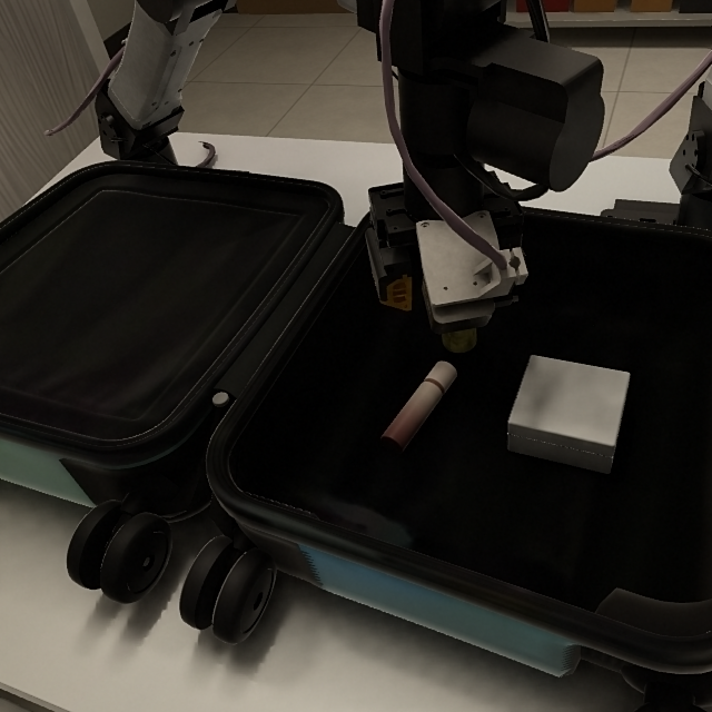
Input: What distance separates the small white box near column 577, row 405 from the small red-white cylinder near column 391, row 439, in centimetres?
Output: 13.7
Input: What's the depth of the small white box near column 577, row 405 in this frame, in centimetres?
Output: 49.7
Input: i need the depth for the small red-white cylinder near column 391, row 439
I need it in centimetres.
Output: 52.1
Input: Which has the larger distance to the camera, the surface at column 250, row 155 or the surface at column 391, row 565?
Output: surface at column 250, row 155
